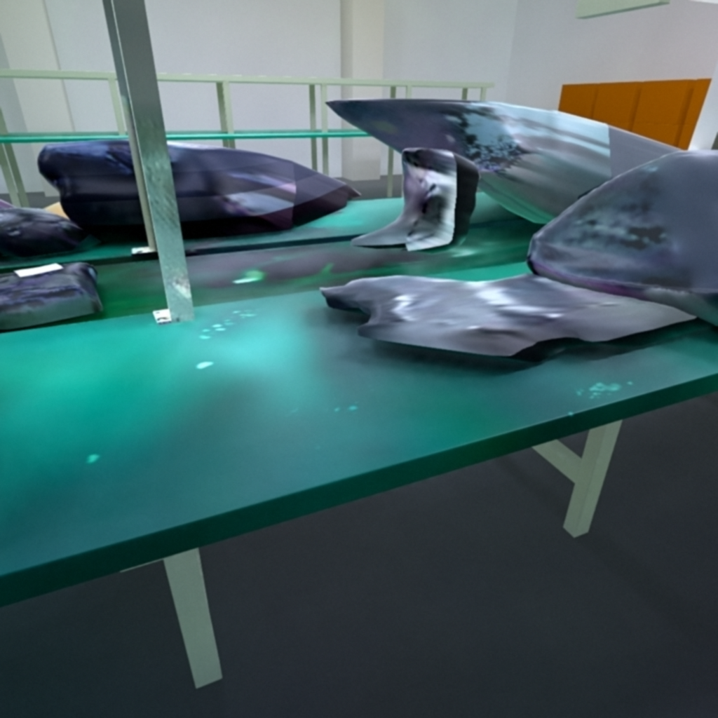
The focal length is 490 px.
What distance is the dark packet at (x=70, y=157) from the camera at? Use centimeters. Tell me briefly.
The dark packet at (x=70, y=157) sits about 91.6 centimetres away.

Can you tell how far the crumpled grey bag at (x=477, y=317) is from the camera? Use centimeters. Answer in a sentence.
The camera is 56.9 centimetres from the crumpled grey bag at (x=477, y=317).

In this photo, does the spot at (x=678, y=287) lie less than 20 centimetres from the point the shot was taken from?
No.

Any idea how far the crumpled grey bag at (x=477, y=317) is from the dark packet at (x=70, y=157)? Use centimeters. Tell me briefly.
Just about 83.0 centimetres.

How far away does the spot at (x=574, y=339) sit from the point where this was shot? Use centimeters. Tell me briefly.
Its depth is about 56.6 centimetres.

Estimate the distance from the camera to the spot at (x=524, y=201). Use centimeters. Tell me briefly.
About 103.1 centimetres.

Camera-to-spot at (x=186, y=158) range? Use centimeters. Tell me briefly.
Estimated at 98.1 centimetres.

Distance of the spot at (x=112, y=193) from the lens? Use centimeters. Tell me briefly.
Looks like 93.0 centimetres.

